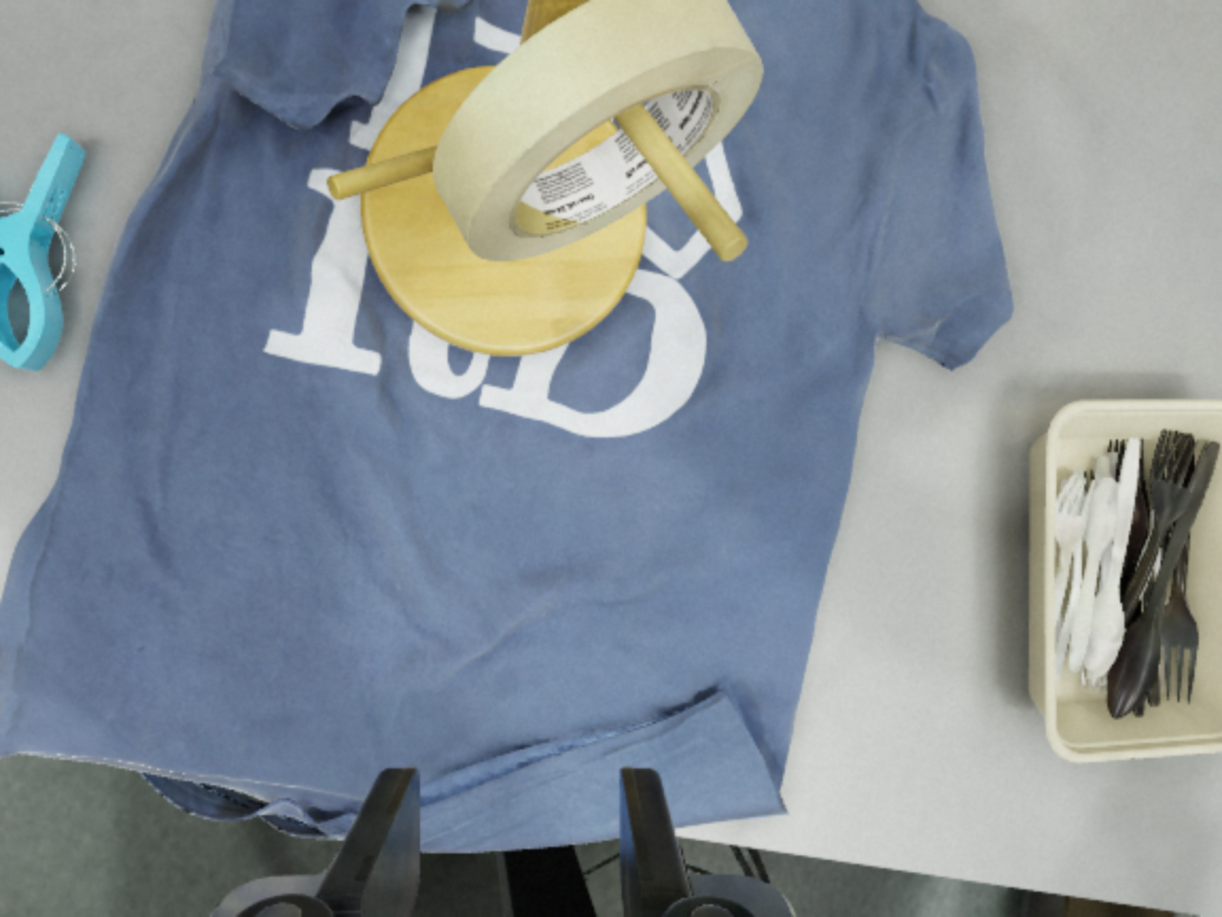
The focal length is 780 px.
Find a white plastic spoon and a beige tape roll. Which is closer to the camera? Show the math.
White plastic spoon: at (1080, 629), depth ≈ 50.8 cm
Beige tape roll: at (652, 41), depth ≈ 21.4 cm
Depths: 21.4 < 50.8
Closer: beige tape roll
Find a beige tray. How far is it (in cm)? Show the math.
Position in the image: (1210, 580)
Edge pixels: (1146, 399), (1146, 757)
Size in the image = 757 − 399 = 358 px
Actual size ≈ 22.3 cm
Distance from the camera = focal length × actual size / size in the image = 780 × 22.3 / 358 = 48.6 cm
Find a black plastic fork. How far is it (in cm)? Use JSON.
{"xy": [1170, 510], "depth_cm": 50.7}
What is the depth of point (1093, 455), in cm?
52.7
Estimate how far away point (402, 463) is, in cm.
45.2
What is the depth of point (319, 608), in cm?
44.5
